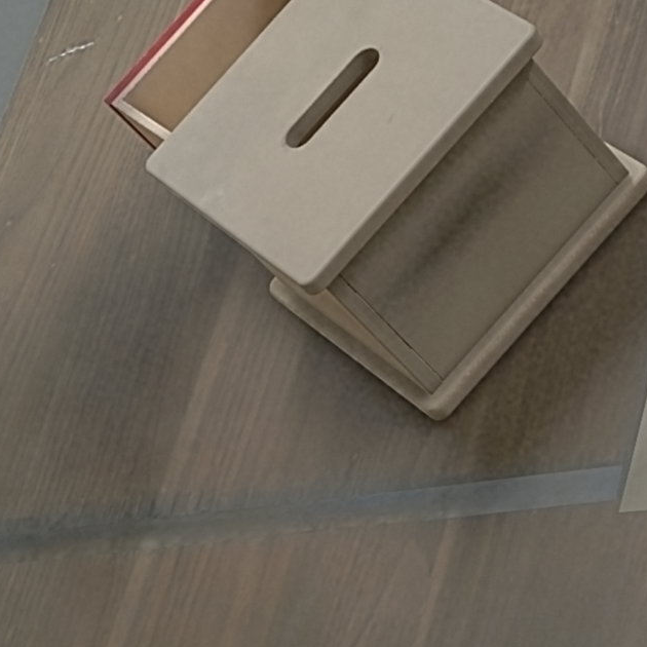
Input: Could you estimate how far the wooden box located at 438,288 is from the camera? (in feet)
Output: 5 feet
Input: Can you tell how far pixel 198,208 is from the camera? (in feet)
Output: 5 feet
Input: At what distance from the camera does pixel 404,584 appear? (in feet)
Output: 5 feet
